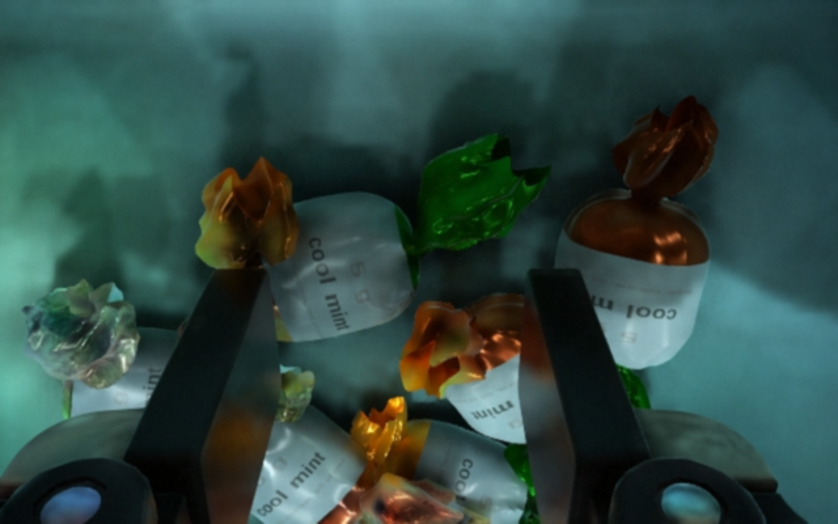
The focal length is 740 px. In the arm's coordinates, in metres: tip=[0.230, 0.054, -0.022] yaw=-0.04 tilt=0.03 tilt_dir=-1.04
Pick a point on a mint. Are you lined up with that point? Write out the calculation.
Mint: pixel (348, 263)
Where the gripper would land: (398, 290)
Gap right in the image ≈ -0.007 m
Gap up in the image ≈ 0.007 m
Image right, in the arm's axes = (cos(yaw), sin(yaw)) = (cos(-0.04), sin(-0.04)) = (0.999, -0.040)
Image up, in the arm's axes = (-sin(yaw), cos(yaw)) = (0.040, 0.999)
Move = gap right * image right + gap up * image up = -0.007 * (0.999, -0.040) + 0.007 * (0.040, 0.999) = (-0.007, 0.007) m
Target = tip + move = (0.230, 0.054) + (-0.007, 0.007) = (0.223, 0.061) m
Length of the move = sqrt((-0.007)^2 + 0.007^2) = 0.010 m
Lined up (within 0.02 m)? 0.010 < 0.02, so yes
